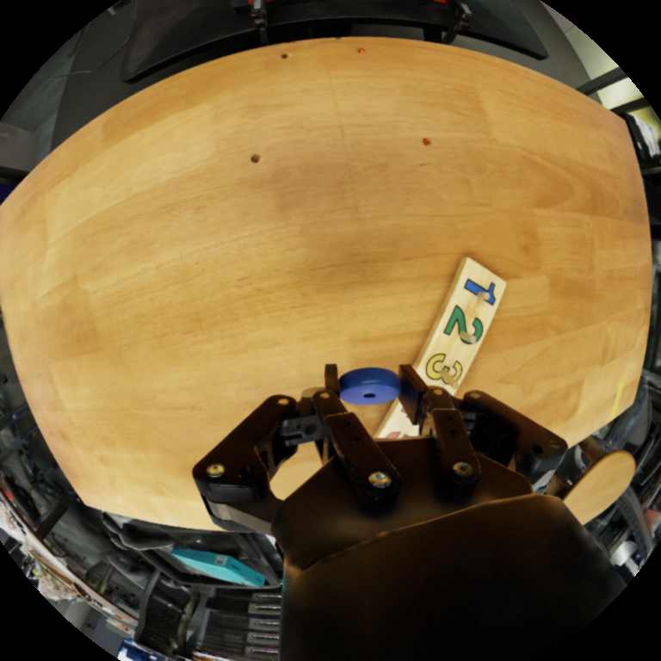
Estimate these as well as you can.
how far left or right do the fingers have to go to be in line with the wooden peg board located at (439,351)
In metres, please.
right by 0.080 metres
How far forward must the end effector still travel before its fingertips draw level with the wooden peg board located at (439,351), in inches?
about 2.6 inches
